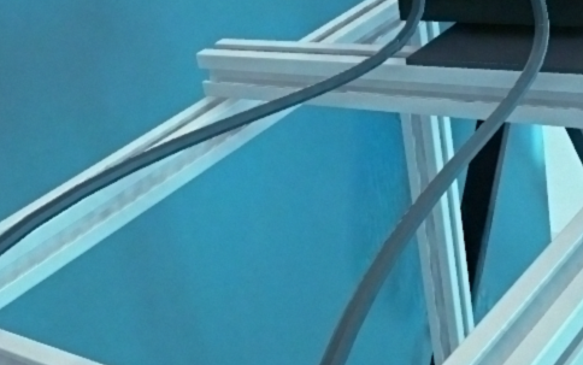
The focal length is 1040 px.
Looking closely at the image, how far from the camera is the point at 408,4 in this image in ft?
1.37

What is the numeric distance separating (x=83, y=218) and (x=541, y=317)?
0.609 feet

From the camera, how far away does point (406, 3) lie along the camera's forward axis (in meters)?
0.42

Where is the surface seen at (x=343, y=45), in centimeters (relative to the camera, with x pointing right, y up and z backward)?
(2.1, 5.6, -42.4)

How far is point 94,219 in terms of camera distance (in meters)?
0.40

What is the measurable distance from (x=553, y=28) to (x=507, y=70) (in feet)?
0.12

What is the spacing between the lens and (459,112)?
15.18 inches

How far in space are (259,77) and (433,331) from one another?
0.27m

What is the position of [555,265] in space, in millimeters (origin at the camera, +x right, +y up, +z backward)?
(70, -22, -286)

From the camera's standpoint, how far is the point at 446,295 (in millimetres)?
634

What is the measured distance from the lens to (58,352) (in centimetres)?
24.9

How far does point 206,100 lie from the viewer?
1.492 ft

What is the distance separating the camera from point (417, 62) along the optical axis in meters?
0.39

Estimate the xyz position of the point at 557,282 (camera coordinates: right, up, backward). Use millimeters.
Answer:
(71, -27, -288)

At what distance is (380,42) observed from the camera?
0.53 metres

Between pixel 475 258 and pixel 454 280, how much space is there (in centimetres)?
43.1

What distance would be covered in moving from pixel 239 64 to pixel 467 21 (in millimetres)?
96
